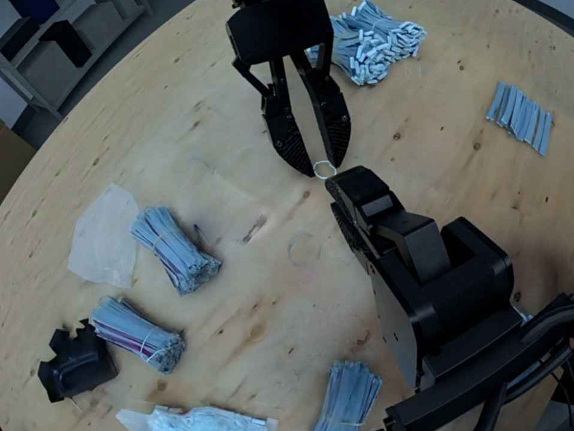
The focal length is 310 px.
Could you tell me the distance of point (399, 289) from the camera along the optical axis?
0.117m

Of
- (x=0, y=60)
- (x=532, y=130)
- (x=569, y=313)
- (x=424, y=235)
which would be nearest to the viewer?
(x=569, y=313)

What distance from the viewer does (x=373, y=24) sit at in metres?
0.350

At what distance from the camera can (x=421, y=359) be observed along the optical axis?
0.116m

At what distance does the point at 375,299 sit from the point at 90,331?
309 millimetres

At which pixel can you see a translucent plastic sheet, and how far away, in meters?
[106,253], 0.298 meters

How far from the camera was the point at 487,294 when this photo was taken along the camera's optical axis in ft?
0.351

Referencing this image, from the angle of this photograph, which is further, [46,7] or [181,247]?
[46,7]

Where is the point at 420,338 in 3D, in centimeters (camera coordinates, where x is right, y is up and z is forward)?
(5.2, -4.9, 10.6)

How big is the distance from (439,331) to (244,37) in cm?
22.6

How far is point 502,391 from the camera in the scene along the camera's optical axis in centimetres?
8.9

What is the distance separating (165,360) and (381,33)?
451 mm

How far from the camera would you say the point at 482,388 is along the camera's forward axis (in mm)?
90

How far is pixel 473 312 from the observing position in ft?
0.354

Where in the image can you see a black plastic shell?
(71, 371)

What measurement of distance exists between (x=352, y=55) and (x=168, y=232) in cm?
28.9

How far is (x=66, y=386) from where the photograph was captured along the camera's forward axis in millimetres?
261

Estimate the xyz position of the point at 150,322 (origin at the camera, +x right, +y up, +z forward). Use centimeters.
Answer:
(-13.4, -10.7, 27.1)
